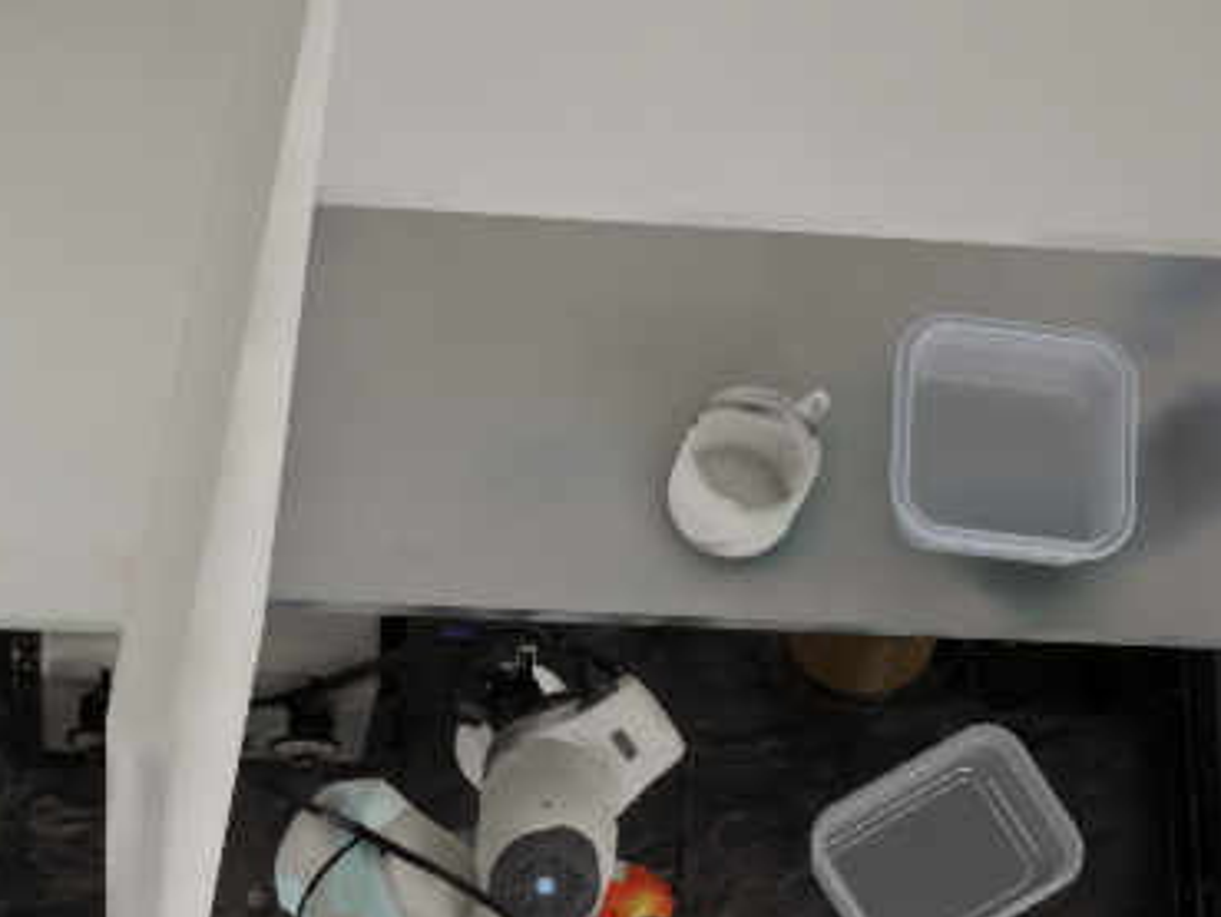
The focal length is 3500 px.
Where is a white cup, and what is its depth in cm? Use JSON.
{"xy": [736, 475], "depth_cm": 213.3}
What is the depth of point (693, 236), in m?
2.184
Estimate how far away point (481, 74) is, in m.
1.641
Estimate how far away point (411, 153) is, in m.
1.622
